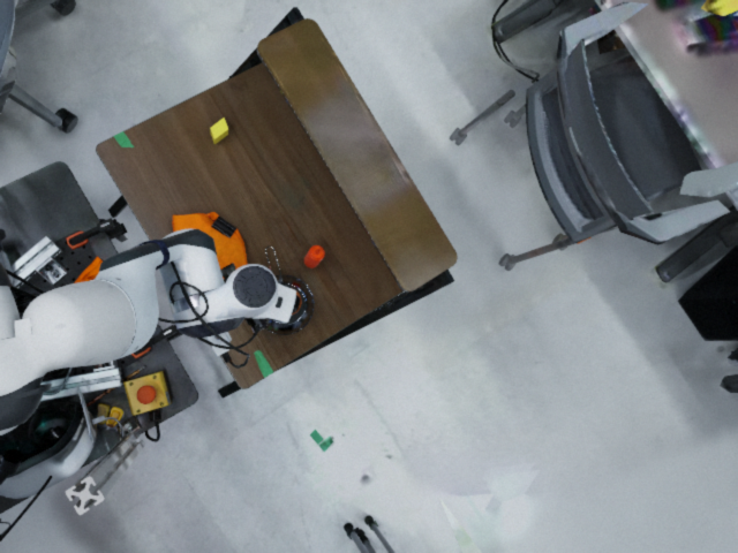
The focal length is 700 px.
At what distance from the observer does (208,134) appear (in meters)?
1.574

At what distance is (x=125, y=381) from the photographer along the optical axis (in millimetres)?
1426

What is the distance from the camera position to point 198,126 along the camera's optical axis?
1572 mm

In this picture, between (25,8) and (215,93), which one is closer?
(215,93)

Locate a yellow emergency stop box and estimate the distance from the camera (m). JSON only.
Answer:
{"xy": [141, 387], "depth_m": 1.390}

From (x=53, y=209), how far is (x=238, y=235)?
0.390 metres

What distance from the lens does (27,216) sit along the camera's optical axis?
4.824 feet

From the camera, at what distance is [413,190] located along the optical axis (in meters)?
1.530

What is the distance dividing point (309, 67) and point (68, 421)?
0.894 meters

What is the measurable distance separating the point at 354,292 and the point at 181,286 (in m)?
0.568

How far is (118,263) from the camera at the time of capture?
0.966 metres

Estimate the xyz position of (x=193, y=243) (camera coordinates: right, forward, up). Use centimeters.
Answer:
(-28.4, 112.7, 5.3)

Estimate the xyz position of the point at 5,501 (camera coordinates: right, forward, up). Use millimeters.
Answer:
(-735, 1408, -456)

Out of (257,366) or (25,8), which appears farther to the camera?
(25,8)

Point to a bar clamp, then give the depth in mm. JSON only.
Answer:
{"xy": [112, 226], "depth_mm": 1467}

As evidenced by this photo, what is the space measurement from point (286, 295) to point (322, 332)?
12.69 inches

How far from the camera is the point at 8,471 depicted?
3.396 ft

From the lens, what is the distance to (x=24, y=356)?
0.814 m

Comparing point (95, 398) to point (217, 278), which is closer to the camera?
point (217, 278)
